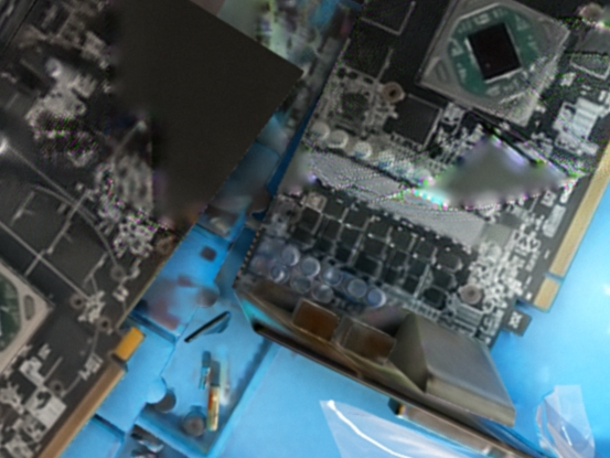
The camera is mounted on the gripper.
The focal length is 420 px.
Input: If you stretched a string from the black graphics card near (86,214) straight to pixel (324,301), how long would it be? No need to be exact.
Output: 4 in.
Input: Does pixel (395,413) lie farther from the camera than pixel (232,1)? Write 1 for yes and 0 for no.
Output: 0
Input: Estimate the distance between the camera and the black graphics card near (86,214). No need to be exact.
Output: 6 in.
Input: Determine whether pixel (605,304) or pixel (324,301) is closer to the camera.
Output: Pixel (324,301).
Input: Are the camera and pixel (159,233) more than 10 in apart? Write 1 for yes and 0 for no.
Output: 0
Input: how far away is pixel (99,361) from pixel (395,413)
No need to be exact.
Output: 4 in.
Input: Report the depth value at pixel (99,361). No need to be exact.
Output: 5 in.
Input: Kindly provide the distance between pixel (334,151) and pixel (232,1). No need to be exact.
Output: 3 in.
